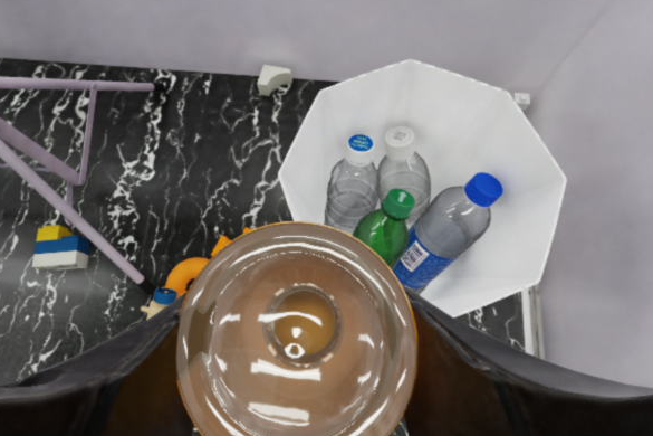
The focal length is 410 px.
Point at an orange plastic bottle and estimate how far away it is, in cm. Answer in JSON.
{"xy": [258, 366], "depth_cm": 10.5}
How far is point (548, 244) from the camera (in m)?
0.297
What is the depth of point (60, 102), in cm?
72.5
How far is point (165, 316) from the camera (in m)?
0.107
